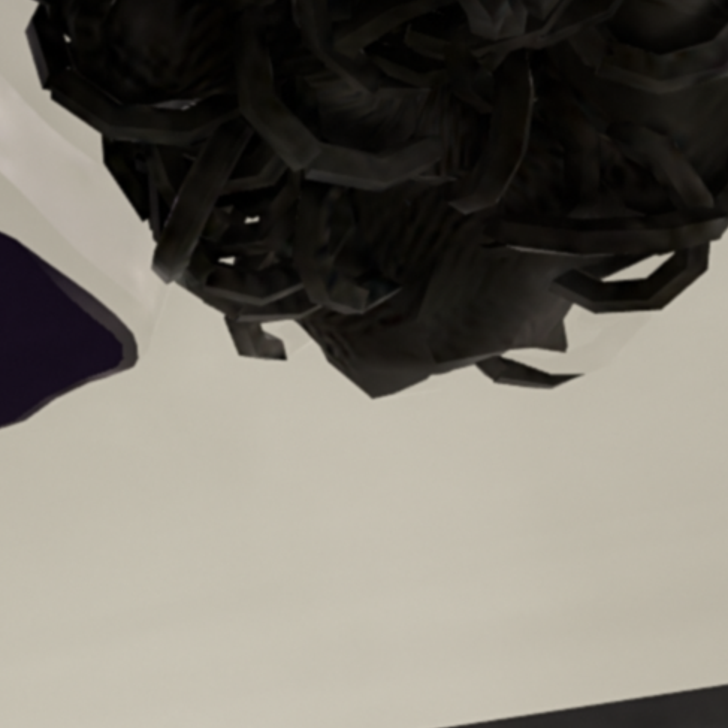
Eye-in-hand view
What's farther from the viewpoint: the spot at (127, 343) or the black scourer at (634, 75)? The spot at (127, 343) is the farther one.
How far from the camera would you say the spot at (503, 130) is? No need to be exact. Roughly 6 inches.
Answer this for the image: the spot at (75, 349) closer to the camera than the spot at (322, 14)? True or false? False
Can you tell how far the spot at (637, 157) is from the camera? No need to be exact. I'd estimate 6 inches.
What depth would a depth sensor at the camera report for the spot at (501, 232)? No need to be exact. Its depth is about 6 inches.
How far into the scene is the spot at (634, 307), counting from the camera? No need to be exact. Looks like 7 inches.
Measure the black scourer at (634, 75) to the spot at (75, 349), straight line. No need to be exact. Approximately 3 inches.
